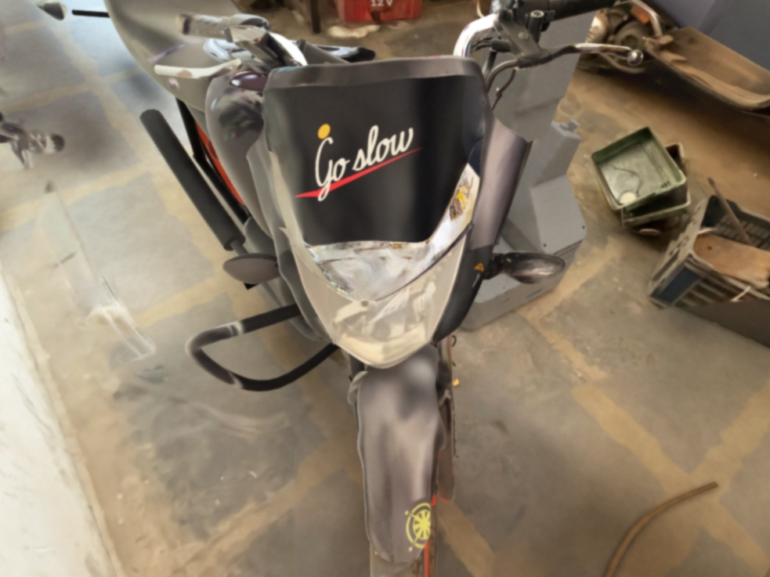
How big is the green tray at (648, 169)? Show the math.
True span ≈ 35.7 cm
Edges: (601, 186), (668, 153)
Span in the image = sqrt((668 - 601)^2 + (186 - 153)^2) = 75 px
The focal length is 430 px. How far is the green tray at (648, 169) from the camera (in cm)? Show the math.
Distance = focal length * true span / span in the image = 430 * 35.7 / 75 = 204.7 cm
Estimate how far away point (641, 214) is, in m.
2.10
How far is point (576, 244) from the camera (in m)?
1.55
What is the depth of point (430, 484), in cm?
73.3
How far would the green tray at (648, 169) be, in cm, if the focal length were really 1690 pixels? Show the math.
Distance = focal length * true span / span in the image = 1690 * 35.7 / 75 = 804.4 cm
